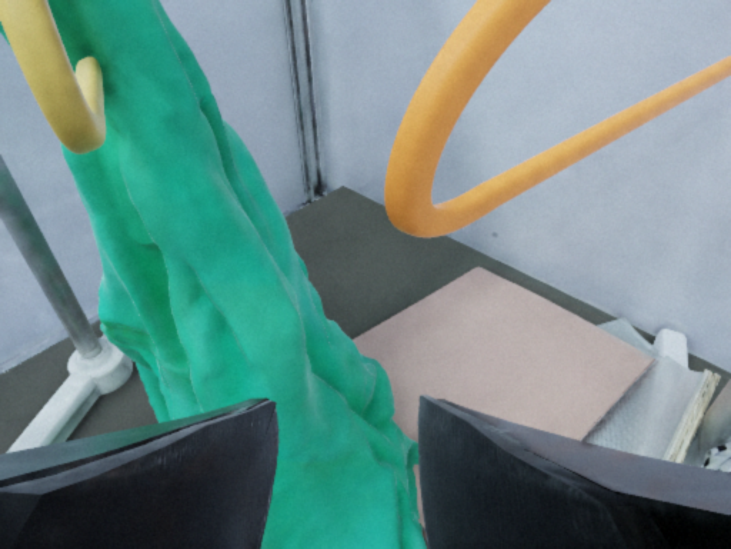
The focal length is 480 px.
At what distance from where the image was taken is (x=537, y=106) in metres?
0.539

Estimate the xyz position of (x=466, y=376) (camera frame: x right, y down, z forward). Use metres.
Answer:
(0.106, 0.108, 0.505)

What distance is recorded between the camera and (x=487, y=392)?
487mm

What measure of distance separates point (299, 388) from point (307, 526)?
0.357ft

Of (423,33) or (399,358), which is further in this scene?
(423,33)

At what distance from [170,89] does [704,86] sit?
0.204 metres

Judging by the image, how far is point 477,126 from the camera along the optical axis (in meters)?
0.605

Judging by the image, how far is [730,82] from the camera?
0.411 m

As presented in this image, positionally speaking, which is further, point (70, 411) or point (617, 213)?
point (617, 213)

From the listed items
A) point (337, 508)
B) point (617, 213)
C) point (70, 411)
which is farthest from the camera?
point (617, 213)

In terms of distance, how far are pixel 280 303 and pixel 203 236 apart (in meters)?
0.054

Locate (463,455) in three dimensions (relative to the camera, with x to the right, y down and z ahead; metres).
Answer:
(0.012, 0.022, 0.057)

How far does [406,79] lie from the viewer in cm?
64.5

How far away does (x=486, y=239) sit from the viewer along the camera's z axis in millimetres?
687

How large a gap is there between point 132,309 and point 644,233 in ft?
1.684

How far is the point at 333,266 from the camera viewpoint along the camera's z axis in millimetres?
678

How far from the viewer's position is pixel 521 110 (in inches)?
21.81
